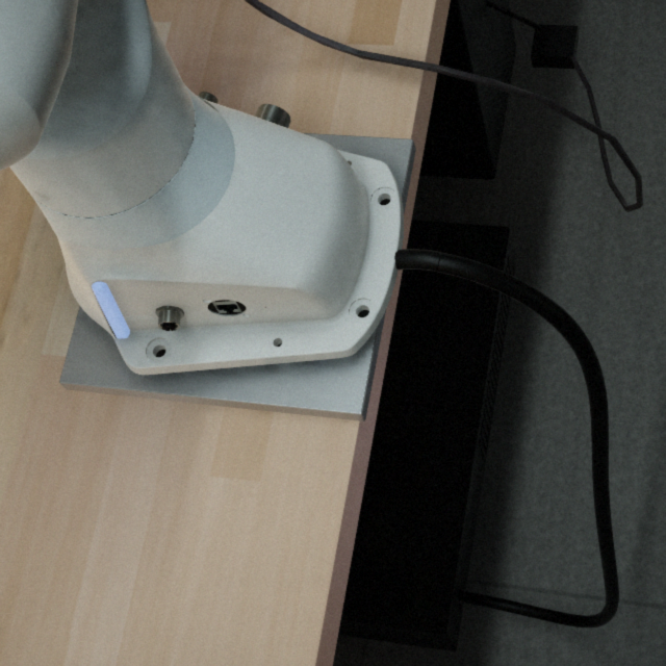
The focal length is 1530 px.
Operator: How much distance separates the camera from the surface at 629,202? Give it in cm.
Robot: The surface at 629,202 sits about 186.3 centimetres away.
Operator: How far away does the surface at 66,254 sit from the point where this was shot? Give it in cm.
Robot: 95.4 centimetres, roughly.
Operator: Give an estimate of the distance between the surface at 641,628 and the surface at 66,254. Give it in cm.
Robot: approx 93.5 centimetres
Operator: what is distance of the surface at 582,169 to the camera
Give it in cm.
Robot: Close to 189.5 centimetres.
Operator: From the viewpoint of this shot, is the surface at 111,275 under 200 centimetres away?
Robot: yes
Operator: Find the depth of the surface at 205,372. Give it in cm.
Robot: The surface at 205,372 sits about 99.2 centimetres away.
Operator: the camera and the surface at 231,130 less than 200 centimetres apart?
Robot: yes
